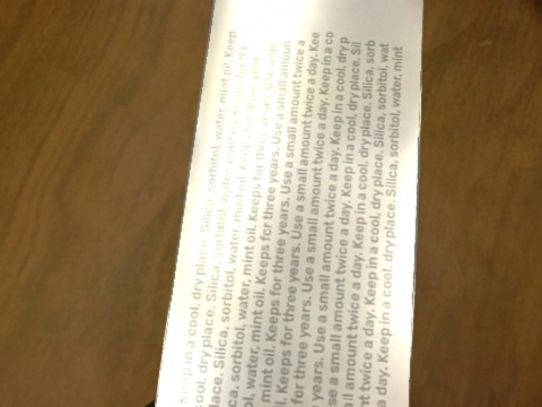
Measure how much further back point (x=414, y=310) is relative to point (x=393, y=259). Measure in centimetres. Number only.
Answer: 18.8
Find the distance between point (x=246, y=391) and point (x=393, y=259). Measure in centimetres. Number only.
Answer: 3.4
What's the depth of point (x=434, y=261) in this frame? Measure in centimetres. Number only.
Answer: 33.0
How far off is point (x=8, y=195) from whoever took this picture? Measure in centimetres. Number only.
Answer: 33.5
